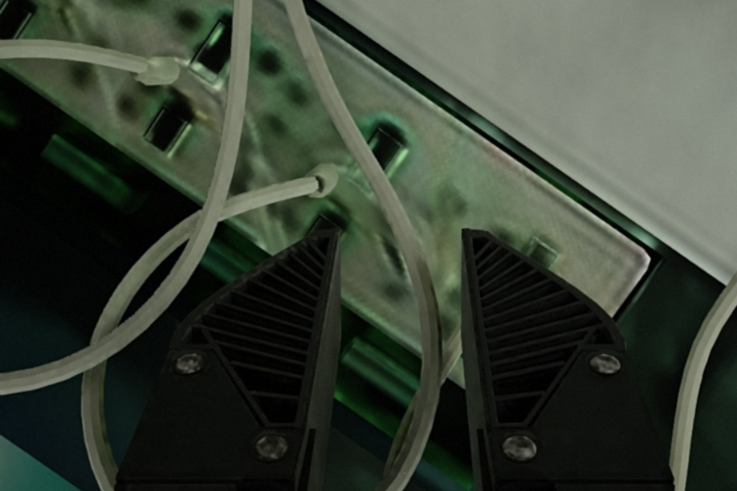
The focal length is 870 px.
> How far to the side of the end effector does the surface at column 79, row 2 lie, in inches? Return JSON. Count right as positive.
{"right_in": -3.6}
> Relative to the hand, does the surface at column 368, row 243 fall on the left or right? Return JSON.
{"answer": "left"}
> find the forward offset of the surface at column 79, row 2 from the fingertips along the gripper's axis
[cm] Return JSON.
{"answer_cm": 6.9}
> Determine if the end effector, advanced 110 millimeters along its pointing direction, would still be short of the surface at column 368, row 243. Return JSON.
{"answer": false}
